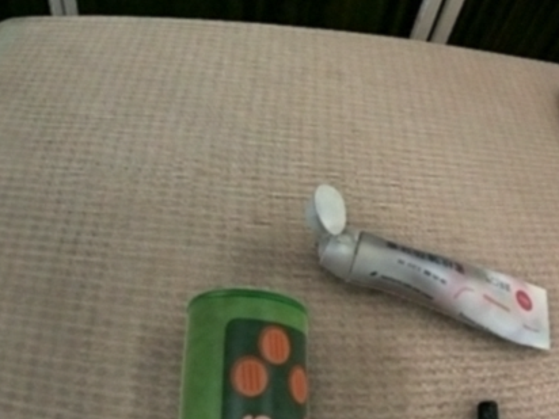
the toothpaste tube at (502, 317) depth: 0.280 metres
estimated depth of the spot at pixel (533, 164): 0.393 metres
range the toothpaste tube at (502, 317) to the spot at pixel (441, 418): 0.077 metres
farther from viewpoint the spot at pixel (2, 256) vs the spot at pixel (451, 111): the spot at pixel (451, 111)
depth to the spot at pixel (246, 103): 0.397 metres
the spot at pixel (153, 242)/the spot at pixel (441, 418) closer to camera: the spot at pixel (441, 418)
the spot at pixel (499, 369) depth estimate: 0.284 metres
